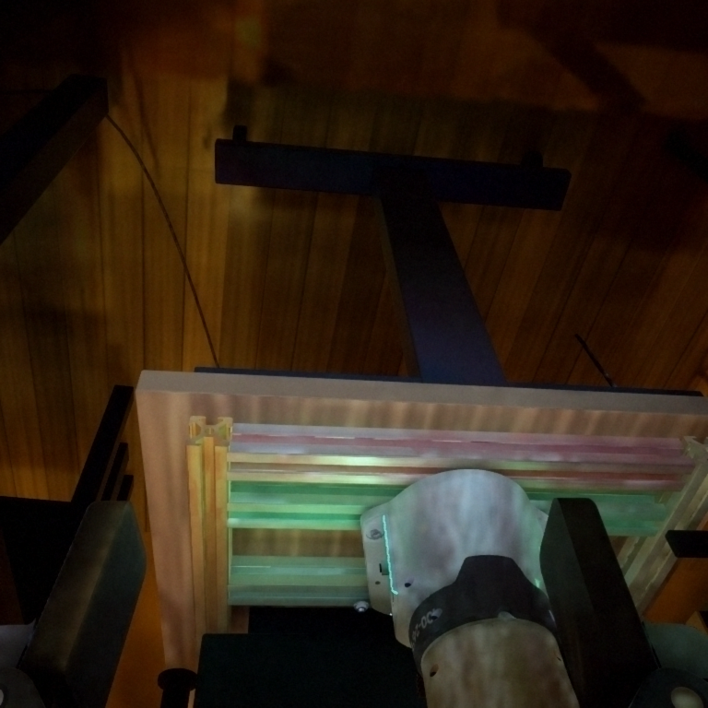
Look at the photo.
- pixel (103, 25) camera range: 1.11 m.
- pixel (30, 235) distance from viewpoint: 1.32 m.
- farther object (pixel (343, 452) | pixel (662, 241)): Pixel (662, 241).
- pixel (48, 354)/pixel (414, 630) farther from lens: Pixel (48, 354).
